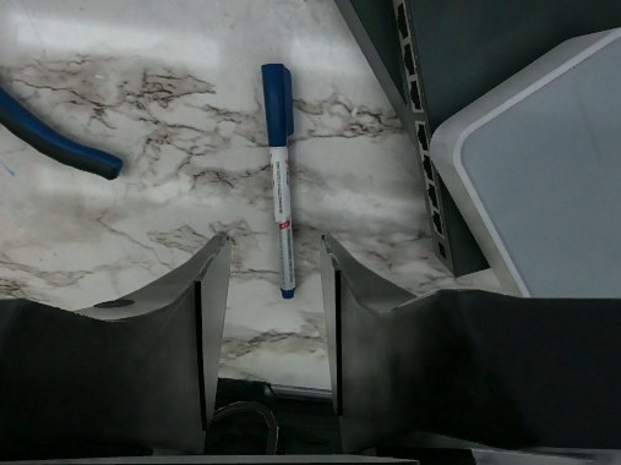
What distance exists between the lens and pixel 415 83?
0.442 ft

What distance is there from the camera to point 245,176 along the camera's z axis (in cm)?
19.2

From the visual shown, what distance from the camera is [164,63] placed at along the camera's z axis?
16.8cm

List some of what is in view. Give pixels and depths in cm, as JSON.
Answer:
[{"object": "marker", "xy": [284, 225], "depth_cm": 19.4}, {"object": "small network switch", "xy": [592, 130], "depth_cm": 11.5}]

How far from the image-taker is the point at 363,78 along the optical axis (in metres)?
0.176

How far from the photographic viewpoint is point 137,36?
16.3 centimetres

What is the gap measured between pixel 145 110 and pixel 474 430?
0.661 ft

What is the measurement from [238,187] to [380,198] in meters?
0.088

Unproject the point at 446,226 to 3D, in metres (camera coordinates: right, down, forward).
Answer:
(0.063, -0.003, 0.152)

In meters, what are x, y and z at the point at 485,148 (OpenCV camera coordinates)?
(0.061, -0.030, 0.116)

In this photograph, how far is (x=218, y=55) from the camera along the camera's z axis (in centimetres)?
16.8

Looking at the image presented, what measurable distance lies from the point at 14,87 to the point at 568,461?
0.504 meters

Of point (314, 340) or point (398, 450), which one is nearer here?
point (398, 450)

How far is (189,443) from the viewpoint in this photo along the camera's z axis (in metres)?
0.087

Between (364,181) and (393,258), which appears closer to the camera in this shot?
(364,181)

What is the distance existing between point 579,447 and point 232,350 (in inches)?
9.46

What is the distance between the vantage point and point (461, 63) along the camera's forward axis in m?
0.127

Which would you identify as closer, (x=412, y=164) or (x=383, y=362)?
(x=383, y=362)
